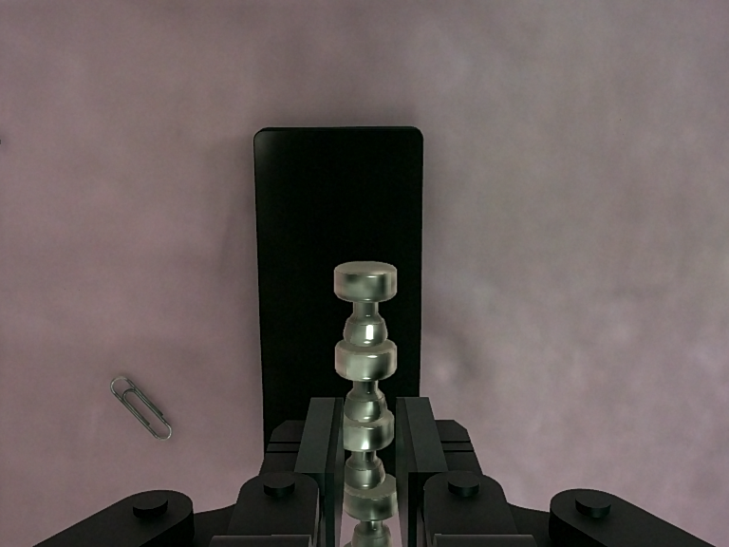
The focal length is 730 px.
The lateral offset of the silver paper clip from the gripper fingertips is 0.080 metres left.
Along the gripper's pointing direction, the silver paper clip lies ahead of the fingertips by 0.099 metres.
